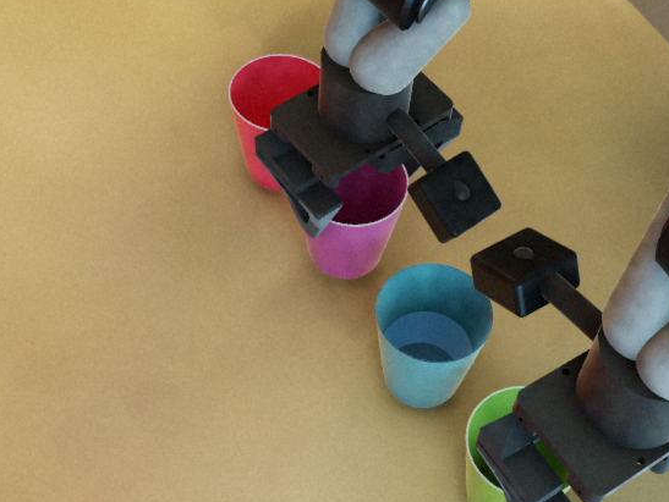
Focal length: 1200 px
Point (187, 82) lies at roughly 1.010 metres from the camera.
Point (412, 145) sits 0.724 metres from the camera.
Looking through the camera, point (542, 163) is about 0.979 metres away.
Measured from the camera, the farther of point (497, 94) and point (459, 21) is point (497, 94).
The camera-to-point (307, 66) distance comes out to 0.919 metres.
